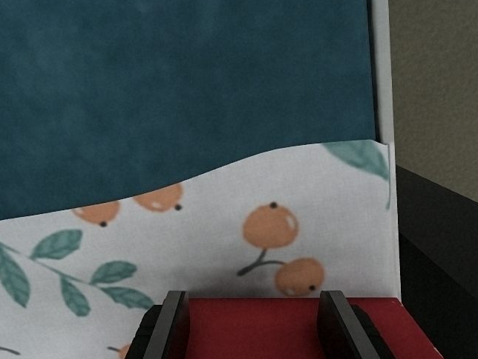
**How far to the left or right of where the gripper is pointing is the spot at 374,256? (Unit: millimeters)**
right by 56mm

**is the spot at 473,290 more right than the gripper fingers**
yes

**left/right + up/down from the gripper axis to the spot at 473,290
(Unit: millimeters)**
right by 232mm, down by 102mm

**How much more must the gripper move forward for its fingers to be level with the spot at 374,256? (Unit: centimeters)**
roughly 2.5cm

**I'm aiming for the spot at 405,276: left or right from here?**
right

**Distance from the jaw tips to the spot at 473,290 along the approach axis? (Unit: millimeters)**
roughly 150mm

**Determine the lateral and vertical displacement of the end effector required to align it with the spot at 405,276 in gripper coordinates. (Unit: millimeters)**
right by 241mm, down by 164mm

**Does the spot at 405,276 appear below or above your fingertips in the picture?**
above

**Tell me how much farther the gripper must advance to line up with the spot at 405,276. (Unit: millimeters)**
roughly 263mm

